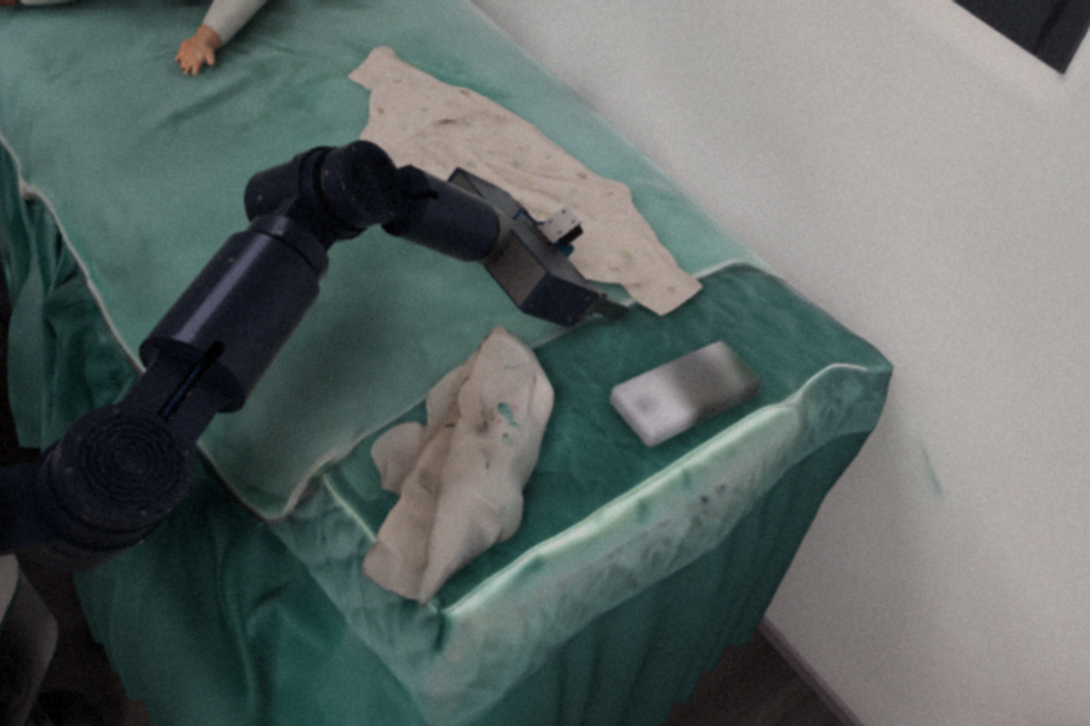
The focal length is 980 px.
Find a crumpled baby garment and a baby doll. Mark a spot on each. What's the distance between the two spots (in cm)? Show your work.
Crumpled baby garment: pixel (497, 410), depth ≈ 86.5 cm
Baby doll: pixel (213, 24), depth ≈ 119.7 cm
Gap in the image plane ≈ 62.3 cm
Depth gap = 119.7 − 86.5 = 33.2 cm
Total distance = √(gap in the image plane² + depth gap²) = √(62.3² + 33.2²) = 70.6 cm
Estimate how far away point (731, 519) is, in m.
1.006
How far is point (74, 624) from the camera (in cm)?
141.1
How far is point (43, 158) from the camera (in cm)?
115.2
